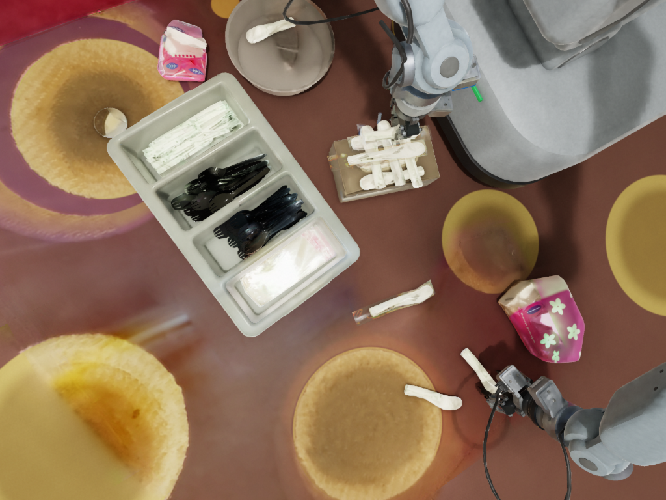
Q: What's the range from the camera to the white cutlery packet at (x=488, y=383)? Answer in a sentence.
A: Looking through the camera, the white cutlery packet at (x=488, y=383) is about 36.4 inches away.
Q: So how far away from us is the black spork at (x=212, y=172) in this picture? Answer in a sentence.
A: The z-distance from the camera to the black spork at (x=212, y=172) is 33.2 inches.
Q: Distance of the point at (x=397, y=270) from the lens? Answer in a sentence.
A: Along the camera's viewing axis, the point at (x=397, y=270) is 36.8 inches out.
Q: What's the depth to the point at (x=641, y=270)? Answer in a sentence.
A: Seen from the camera, the point at (x=641, y=270) lies at a depth of 40.9 inches.
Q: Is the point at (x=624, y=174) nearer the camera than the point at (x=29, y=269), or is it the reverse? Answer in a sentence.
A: The nearer to the camera, of the point at (x=624, y=174) and the point at (x=29, y=269), is the point at (x=29, y=269).
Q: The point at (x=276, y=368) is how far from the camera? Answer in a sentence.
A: Seen from the camera, the point at (x=276, y=368) lies at a depth of 34.4 inches.
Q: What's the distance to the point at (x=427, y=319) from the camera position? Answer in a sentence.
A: From where the picture was taken, the point at (x=427, y=319) is about 36.9 inches away.
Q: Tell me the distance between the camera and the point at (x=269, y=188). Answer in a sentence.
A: The point at (x=269, y=188) lies at roughly 32.6 inches from the camera.
